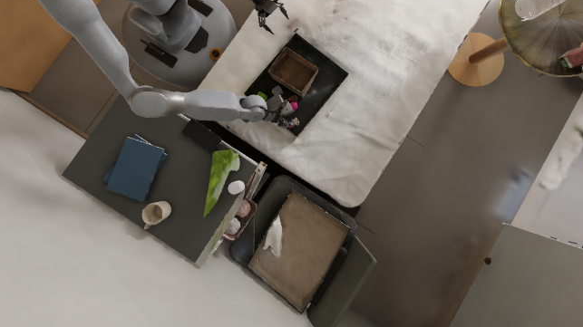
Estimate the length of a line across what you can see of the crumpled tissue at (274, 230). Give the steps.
True span ≈ 15.2 cm
Opposite edges: (271, 247), (278, 214)
Span in the image = √((278 - 271)² + (247 - 214)²) = 34 px
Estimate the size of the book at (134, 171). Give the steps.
True span ≈ 21.4 cm
Opposite edges: (125, 195), (145, 143)
Span in the image = √((145 - 125)² + (195 - 143)²) = 56 px
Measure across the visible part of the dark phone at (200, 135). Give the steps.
True span ≈ 15.5 cm
Opposite edges: (186, 125), (217, 146)
Span in the image = √((217 - 186)² + (146 - 125)²) = 37 px
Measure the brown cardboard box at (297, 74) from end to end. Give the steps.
True span ≈ 20.2 cm
Opposite edges: (275, 60), (311, 83)
Span in the image = √((311 - 275)² + (83 - 60)²) = 43 px
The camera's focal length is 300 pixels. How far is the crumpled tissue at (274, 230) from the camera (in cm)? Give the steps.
Distance = focal length × true span / span in the image = 300 × 15.2 / 34 = 134.1 cm
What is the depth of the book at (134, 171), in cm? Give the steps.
Distance = focal length × true span / span in the image = 300 × 21.4 / 56 = 114.6 cm
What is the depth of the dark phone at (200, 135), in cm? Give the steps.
Distance = focal length × true span / span in the image = 300 × 15.5 / 37 = 125.7 cm
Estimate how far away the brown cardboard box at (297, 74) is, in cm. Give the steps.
Distance = focal length × true span / span in the image = 300 × 20.2 / 43 = 140.9 cm
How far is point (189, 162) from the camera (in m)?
1.23
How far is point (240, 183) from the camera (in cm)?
117.6
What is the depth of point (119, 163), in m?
1.19
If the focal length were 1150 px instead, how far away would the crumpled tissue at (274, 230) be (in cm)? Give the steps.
Distance = focal length × true span / span in the image = 1150 × 15.2 / 34 = 514.1 cm
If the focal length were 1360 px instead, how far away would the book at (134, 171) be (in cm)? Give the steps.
Distance = focal length × true span / span in the image = 1360 × 21.4 / 56 = 519.7 cm
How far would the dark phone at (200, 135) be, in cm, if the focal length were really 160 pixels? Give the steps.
Distance = focal length × true span / span in the image = 160 × 15.5 / 37 = 67.0 cm
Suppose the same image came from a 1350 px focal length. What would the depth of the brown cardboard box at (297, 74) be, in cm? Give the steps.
Distance = focal length × true span / span in the image = 1350 × 20.2 / 43 = 634.2 cm
